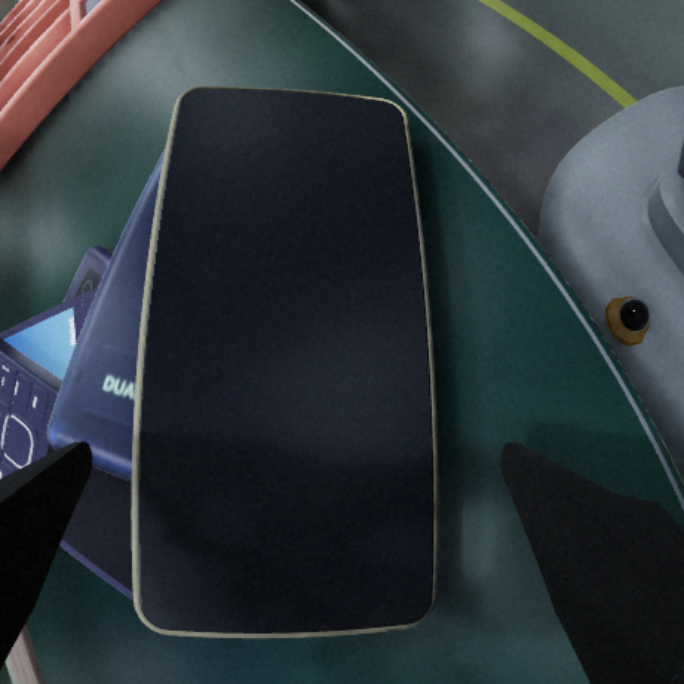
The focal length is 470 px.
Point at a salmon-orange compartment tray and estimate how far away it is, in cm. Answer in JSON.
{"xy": [22, 51], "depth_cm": 34.1}
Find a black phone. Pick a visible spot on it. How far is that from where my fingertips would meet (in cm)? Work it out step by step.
Where the fingertips would meet: at (294, 436), depth ~ 9.3 cm
Black phone: at (255, 474), depth ~ 9.7 cm
Ahead = object depth - fingertip depth = 9.7 - 9.3 = 0.4 cm
Right of the fingertips ~ -0.8 cm
Down from the fingertips ~ 0.9 cm
Total distance = sqrt(ahead**2 + right**2 + down**2) = sqrt(0.4**2 + (-0.8)**2 + 0.9**2) = 1.3 cm
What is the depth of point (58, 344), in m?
0.159
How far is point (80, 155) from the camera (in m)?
0.246
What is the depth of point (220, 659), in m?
0.133
